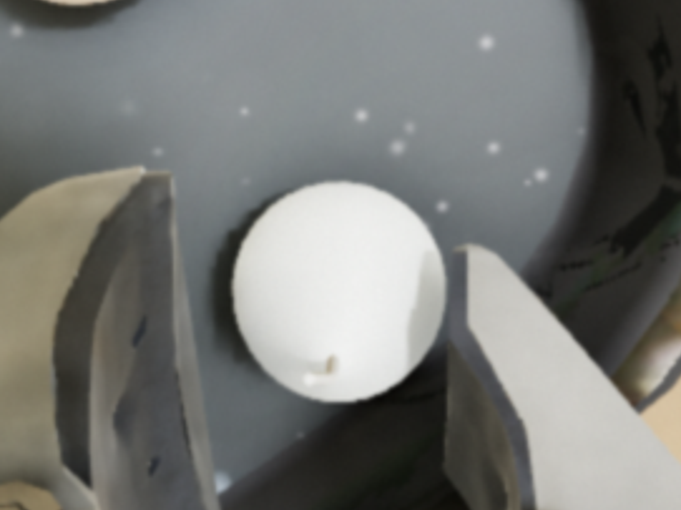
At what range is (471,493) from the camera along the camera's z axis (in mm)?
117

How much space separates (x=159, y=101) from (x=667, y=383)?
0.068 m

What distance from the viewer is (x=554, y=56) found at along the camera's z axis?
138 millimetres

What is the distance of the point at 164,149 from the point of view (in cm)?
14.2

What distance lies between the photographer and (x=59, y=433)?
0.083 metres

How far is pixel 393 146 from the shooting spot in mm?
141

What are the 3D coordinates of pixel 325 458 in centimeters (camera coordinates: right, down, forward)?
(-0.2, 2.6, 14.9)

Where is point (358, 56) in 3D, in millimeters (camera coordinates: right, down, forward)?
(2, -24, 138)

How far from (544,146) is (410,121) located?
0.65 inches

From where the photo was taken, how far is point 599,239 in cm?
13.7

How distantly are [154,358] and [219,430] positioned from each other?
0.165ft

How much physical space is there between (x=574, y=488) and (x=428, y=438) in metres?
0.043

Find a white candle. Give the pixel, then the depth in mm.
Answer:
[350,337], 112 mm

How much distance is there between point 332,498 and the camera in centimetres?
14.0

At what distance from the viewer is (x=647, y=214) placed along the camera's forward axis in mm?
128
